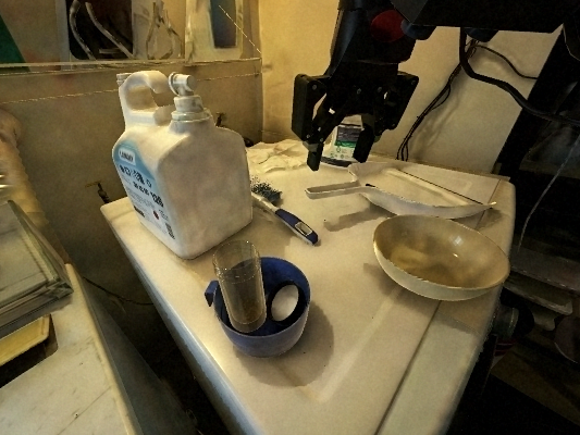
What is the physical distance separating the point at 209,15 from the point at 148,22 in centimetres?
25.3

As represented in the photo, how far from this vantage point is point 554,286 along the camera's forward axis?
0.922 metres

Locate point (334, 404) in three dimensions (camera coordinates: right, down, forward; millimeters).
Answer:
(37, 166, 210)

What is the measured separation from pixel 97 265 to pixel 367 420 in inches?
38.13

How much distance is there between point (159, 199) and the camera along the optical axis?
304 mm

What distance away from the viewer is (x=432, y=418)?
0.672 feet

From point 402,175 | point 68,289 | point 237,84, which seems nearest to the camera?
point 68,289

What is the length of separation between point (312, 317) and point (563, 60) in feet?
3.124

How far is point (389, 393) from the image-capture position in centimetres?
21.8

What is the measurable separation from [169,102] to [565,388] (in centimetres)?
204.9

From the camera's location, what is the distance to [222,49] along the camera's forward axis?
822 mm

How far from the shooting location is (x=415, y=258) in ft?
1.156

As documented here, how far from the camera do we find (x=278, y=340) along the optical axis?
0.718 ft

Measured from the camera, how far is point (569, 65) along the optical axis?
2.214 ft

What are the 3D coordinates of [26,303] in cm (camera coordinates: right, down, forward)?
(-45.6, 14.9, 35.4)

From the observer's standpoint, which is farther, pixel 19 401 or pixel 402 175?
pixel 402 175

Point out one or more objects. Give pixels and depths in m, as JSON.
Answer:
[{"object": "white dustpan", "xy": [421, 199], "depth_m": 0.502}, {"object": "bowl", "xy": [424, 250], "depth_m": 0.362}, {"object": "clear container", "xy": [249, 302], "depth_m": 0.234}, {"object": "large white detergent jug", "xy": [182, 209], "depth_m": 0.307}]

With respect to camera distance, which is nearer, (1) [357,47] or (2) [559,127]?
(1) [357,47]
